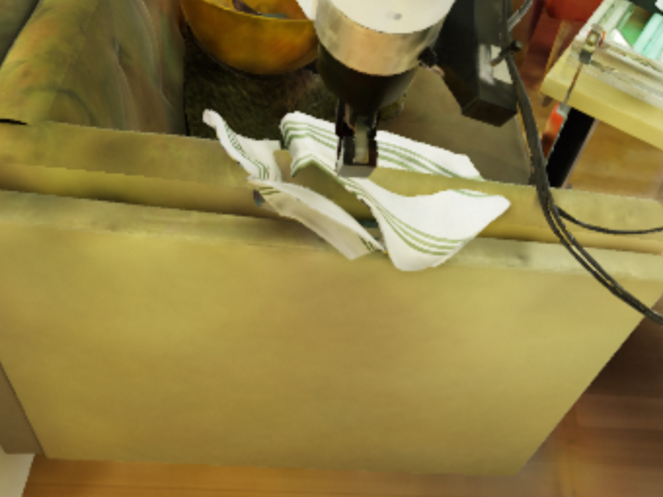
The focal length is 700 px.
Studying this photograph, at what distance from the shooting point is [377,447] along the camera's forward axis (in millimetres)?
1100

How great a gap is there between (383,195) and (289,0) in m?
0.697

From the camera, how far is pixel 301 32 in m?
1.116

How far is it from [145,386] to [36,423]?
0.210 meters

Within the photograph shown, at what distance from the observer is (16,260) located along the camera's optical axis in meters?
0.763

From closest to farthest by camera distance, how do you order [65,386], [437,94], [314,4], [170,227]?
[314,4], [170,227], [65,386], [437,94]

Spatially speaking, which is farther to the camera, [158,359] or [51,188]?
[158,359]

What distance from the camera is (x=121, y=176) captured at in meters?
0.757

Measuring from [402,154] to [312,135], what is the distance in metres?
0.107

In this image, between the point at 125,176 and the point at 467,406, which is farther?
the point at 467,406

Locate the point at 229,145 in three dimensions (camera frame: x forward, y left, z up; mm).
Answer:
(706, 99, 101)

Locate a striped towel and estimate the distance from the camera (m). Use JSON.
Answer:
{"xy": [445, 221], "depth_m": 0.748}

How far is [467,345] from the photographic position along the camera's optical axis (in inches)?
34.16

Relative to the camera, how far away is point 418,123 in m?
1.276

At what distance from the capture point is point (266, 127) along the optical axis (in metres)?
1.163

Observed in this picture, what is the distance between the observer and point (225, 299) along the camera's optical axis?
0.802 m

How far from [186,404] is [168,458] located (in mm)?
196

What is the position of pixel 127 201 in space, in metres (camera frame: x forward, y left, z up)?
(0.781, 0.217, 0.050)
